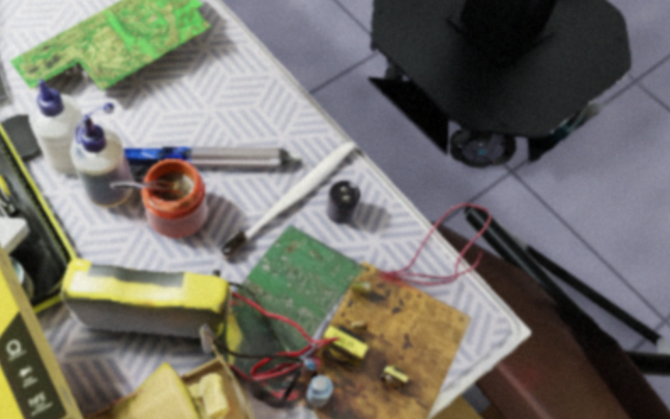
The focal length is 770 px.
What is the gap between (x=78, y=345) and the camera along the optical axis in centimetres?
74.9

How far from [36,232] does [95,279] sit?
0.139 meters

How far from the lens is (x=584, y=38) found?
1.722 metres

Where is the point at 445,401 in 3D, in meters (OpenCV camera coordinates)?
(0.106, 0.183, 0.759)

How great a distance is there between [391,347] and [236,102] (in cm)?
33.7

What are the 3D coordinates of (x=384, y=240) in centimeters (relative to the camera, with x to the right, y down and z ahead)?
(5.3, 3.3, 83.1)

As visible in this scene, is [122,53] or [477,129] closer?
[122,53]

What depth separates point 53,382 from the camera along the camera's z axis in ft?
1.806

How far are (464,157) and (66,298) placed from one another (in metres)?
1.255

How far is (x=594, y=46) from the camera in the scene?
1.713 meters

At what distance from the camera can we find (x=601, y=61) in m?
1.694

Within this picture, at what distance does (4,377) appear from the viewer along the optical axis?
54.7 cm

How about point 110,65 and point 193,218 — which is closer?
point 193,218

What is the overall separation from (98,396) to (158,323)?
0.087 metres

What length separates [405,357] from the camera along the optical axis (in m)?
0.771

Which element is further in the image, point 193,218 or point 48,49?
point 48,49

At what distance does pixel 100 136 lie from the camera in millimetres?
734

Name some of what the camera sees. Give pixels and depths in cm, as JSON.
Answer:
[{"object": "brown circuit board", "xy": [378, 396], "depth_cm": 75.1}, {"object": "green circuit board", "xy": [127, 41], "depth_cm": 87.6}]
